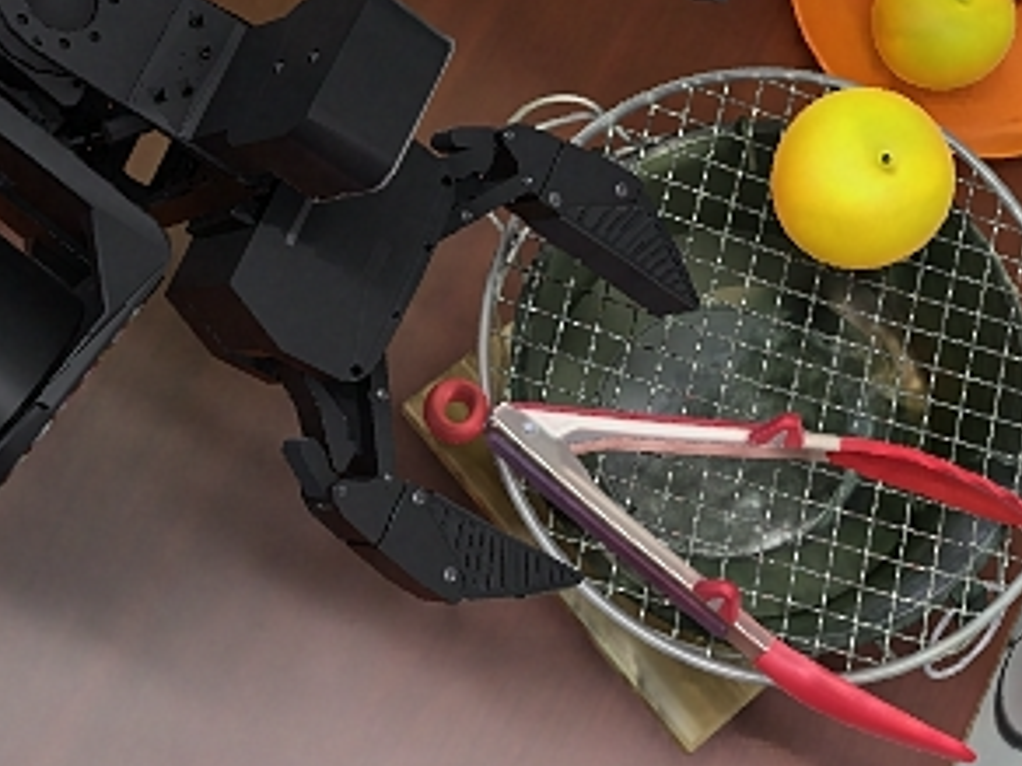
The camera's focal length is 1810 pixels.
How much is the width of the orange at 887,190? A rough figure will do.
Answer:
7 cm.
